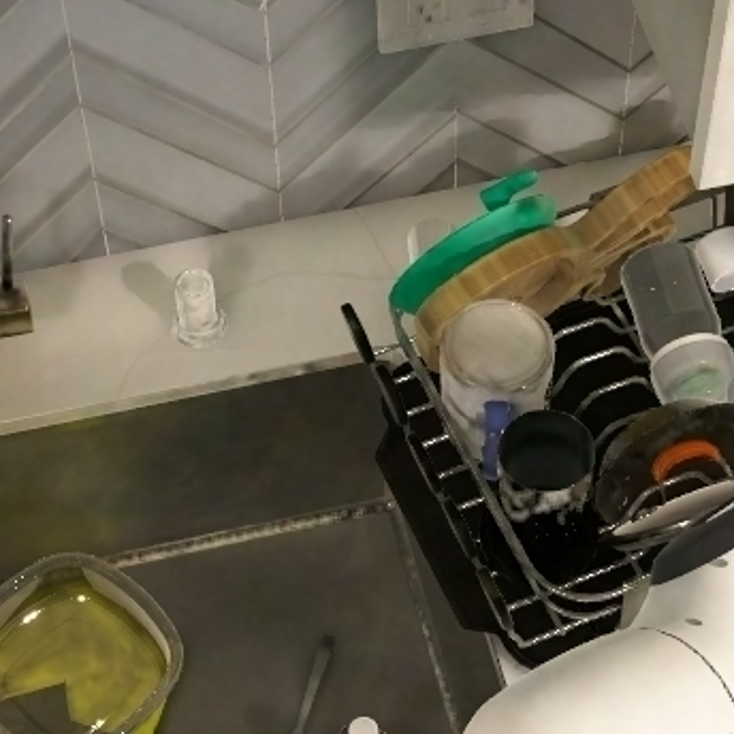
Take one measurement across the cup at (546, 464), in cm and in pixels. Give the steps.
Real size ≈ 10.6 cm
Opposite edges: (546, 409), (546, 552)
Size in pixels = 552 − 409 = 143 px
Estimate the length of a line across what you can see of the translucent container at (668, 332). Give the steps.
Real size ≈ 6.1 cm
Opposite edges: (640, 341), (718, 317)
Size in pixels = √((718 − 640)² + (341 − 317)²) = 82 px
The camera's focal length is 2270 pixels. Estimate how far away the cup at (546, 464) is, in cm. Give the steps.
Distance from the camera = focal length × real size / size in pixels = 2270 × 10.6 / 143 = 168.3 cm
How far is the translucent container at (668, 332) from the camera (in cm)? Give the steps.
Distance from the camera = focal length × real size / size in pixels = 2270 × 6.1 / 82 = 168.9 cm
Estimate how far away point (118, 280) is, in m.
1.85
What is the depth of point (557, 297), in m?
1.71
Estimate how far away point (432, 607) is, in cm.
191.4
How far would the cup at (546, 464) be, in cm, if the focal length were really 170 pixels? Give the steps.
Distance from the camera = focal length × real size / size in pixels = 170 × 10.6 / 143 = 12.6 cm
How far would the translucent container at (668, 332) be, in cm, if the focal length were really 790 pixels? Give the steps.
Distance from the camera = focal length × real size / size in pixels = 790 × 6.1 / 82 = 58.8 cm
